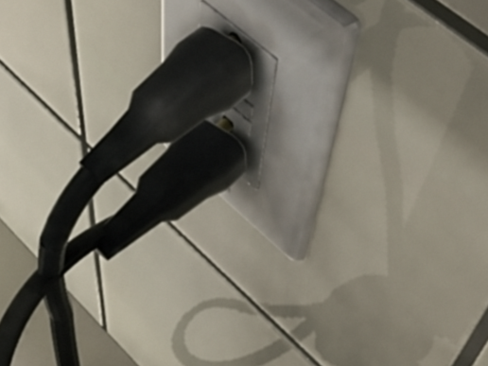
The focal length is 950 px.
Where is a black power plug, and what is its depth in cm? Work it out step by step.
Position in the image: (154, 114)
Endpoints: (82, 167), (243, 46)
Span in pixels = √((243 − 82)² + (167 − 46)²) = 201 px
Real span ≈ 5.8 cm
Depth = focal length × real span / span in pixels = 950 × 5.8 / 201 = 27.4 cm
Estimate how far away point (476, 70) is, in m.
0.22
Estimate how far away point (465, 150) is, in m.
0.24
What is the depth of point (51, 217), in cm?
27.6
